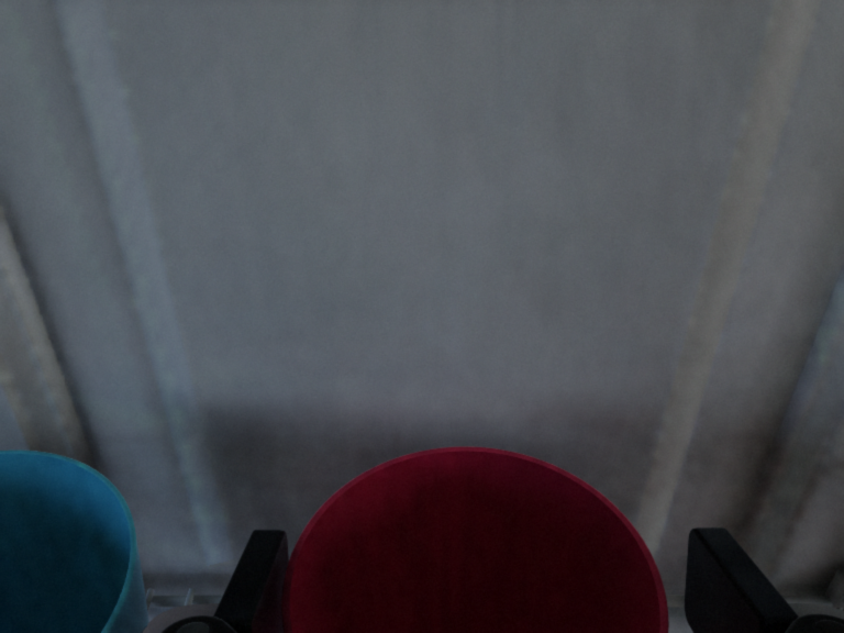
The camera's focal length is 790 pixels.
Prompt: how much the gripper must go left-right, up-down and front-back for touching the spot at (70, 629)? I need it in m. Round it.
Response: 0.11 to the left, 0.04 down, 0.03 forward

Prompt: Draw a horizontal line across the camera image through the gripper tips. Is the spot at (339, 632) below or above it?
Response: Below

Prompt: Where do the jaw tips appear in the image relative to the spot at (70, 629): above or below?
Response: Above

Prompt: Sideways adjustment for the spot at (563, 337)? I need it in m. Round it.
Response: 0.02 to the right

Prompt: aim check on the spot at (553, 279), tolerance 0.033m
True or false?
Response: False

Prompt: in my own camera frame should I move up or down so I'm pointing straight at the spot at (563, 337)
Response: up

